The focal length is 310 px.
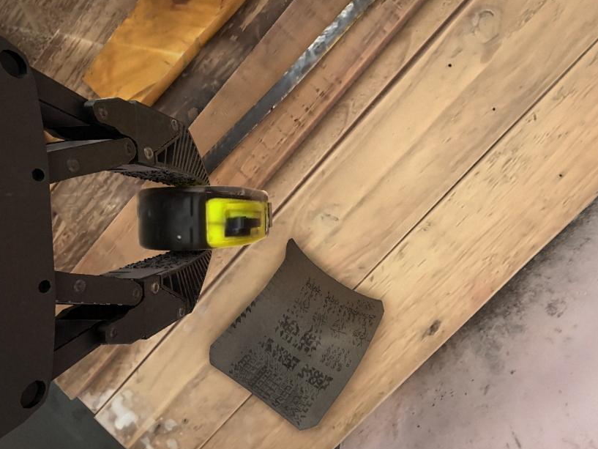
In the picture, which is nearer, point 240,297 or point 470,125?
point 470,125

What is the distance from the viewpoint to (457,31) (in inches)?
9.91

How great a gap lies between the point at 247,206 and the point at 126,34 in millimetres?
224

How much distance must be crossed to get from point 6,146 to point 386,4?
0.272m

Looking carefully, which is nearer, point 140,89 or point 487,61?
point 487,61

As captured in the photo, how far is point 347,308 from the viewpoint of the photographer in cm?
28.0

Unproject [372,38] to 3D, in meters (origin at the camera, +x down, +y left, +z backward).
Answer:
(-0.151, -0.061, -0.247)

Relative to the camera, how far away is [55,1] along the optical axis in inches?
12.26

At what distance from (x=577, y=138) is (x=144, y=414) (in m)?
0.474

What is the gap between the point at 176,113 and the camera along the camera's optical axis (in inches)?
11.79

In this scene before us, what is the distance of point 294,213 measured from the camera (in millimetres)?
287

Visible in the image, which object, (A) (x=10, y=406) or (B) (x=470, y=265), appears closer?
(A) (x=10, y=406)

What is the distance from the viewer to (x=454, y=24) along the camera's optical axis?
25.2 centimetres

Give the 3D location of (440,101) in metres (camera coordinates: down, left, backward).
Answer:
(-0.106, -0.123, -0.258)

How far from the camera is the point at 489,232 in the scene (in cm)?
25.8

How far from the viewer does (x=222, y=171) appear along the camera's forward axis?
27.7 cm

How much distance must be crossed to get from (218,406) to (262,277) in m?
0.137
